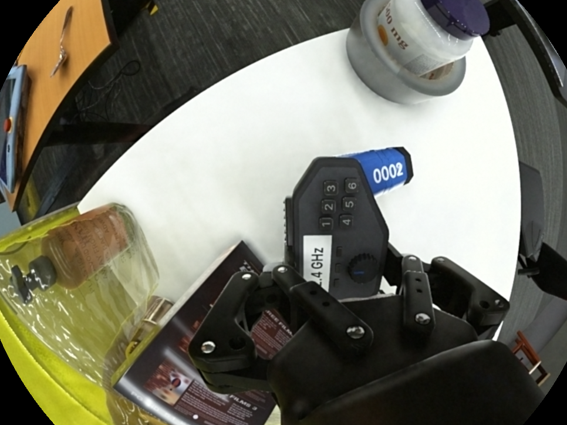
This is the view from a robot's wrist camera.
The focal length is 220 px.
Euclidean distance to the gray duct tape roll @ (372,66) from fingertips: 14.5 centimeters.
